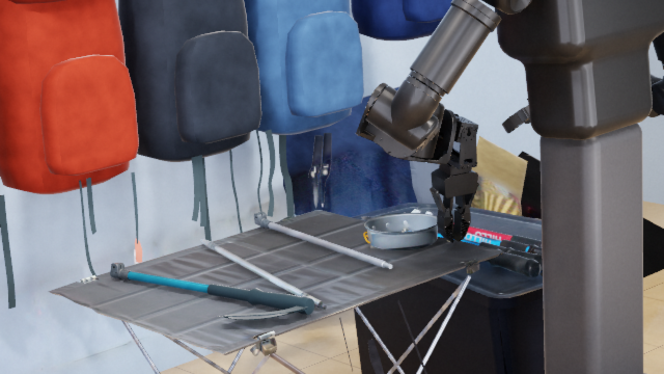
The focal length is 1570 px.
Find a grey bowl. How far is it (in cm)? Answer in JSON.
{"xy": [386, 226], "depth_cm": 338.3}
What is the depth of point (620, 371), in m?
3.10
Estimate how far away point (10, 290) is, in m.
3.29
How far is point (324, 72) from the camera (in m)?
3.72
